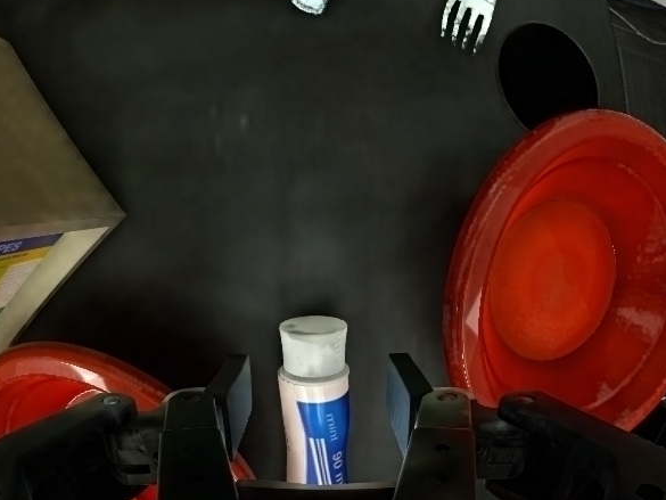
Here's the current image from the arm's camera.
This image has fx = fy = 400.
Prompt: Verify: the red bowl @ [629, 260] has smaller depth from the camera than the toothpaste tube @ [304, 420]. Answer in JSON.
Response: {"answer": false}

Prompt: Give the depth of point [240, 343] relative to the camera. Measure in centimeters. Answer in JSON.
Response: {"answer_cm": 19}

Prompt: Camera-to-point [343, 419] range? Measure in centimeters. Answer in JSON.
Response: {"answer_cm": 17}

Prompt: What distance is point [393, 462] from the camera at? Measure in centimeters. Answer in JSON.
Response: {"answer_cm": 21}

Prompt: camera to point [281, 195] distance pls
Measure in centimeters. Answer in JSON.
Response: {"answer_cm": 19}

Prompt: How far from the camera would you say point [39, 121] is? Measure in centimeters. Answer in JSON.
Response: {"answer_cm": 15}

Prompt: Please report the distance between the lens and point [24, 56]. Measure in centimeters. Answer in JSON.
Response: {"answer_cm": 16}

